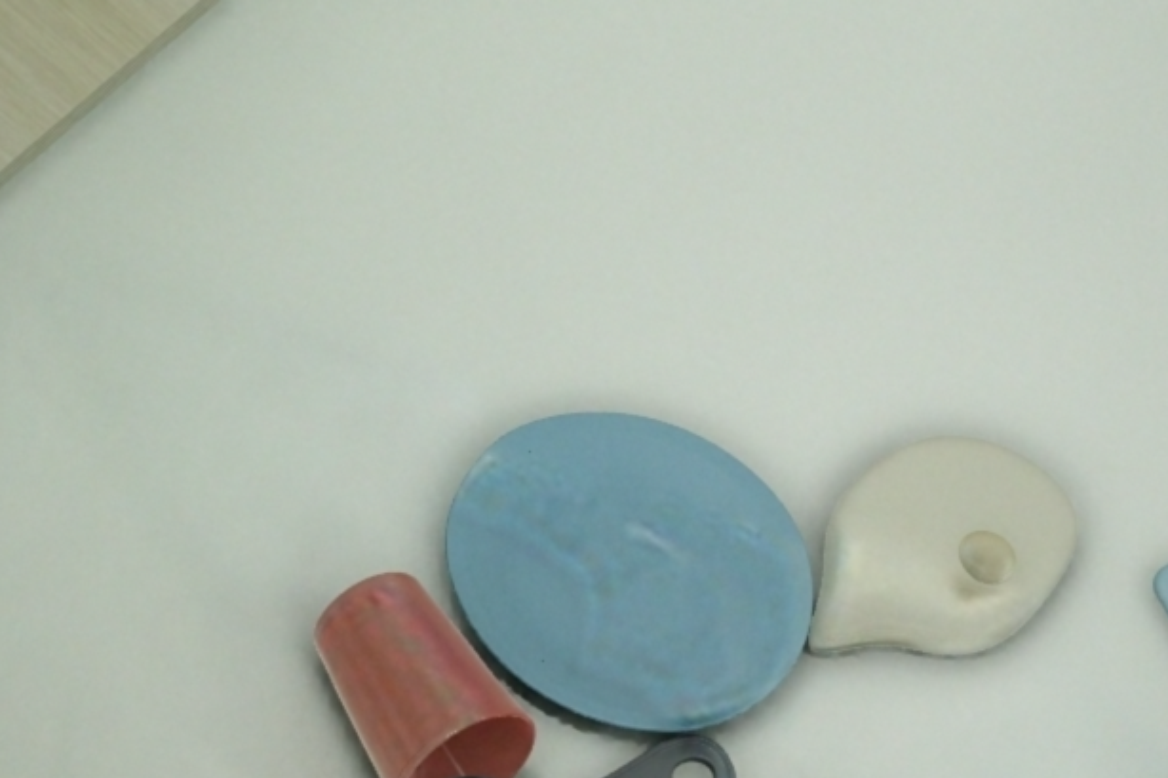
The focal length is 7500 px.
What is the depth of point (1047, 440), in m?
2.05
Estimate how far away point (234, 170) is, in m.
2.02
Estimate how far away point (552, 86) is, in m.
2.07
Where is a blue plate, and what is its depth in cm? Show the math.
Location: (657, 613)
Opposite edges: (460, 486), (798, 655)
Size in the image = √((798 - 460)² + (655 - 486)²) = 378 px
True size ≈ 10.0 cm
Depth = focal length · true size / size in the image = 7500 · 10.0 / 378 = 198.4 cm
